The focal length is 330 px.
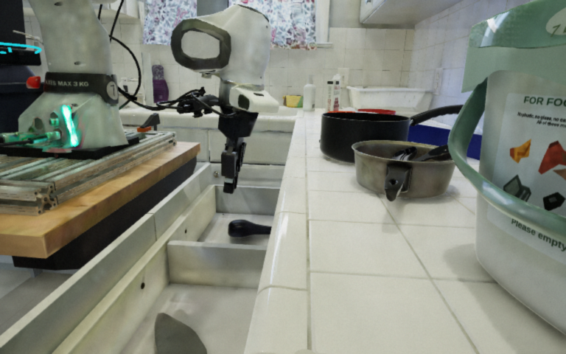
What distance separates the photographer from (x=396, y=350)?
0.203 meters

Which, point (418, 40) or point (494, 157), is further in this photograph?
point (418, 40)

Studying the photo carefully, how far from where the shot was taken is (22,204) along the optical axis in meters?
0.469

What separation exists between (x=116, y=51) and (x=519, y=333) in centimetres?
230.5

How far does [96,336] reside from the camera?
0.370 meters

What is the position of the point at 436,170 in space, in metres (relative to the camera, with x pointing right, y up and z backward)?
(0.212, 0.009, -0.454)

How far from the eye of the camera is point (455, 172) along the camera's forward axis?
0.619 metres

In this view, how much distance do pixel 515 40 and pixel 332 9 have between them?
1.866m

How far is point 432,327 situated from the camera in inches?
8.78

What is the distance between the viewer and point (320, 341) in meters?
0.209

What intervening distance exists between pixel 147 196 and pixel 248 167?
825 mm

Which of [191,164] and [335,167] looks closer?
[335,167]

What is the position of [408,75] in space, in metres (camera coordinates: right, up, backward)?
(0.734, 0.592, -1.924)

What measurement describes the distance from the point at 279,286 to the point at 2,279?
7.193 feet

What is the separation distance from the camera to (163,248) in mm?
544

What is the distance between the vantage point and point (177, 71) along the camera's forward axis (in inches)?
79.18

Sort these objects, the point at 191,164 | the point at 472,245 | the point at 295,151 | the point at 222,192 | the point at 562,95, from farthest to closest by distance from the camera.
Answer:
the point at 191,164, the point at 222,192, the point at 295,151, the point at 472,245, the point at 562,95
